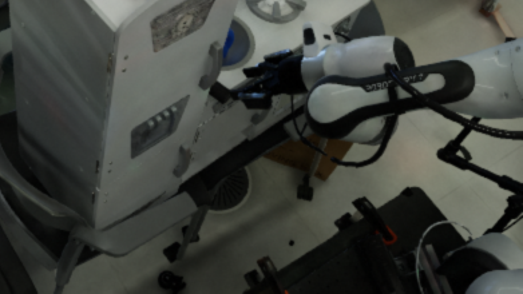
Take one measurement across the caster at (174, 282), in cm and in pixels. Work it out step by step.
True size: about 8.1 cm
Edge pixels: (159, 275), (184, 288)
Apparent size = sqrt((184 - 159)^2 + (288 - 275)^2) = 28 px
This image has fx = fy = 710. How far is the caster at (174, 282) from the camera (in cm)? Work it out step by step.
Depth = focal length * true size / apparent size = 710 * 8.1 / 28 = 205.4 cm
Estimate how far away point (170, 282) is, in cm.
207.2
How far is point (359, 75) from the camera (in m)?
1.163
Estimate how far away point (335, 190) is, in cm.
236.4
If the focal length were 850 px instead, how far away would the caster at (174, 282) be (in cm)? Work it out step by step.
Depth = focal length * true size / apparent size = 850 * 8.1 / 28 = 245.9 cm
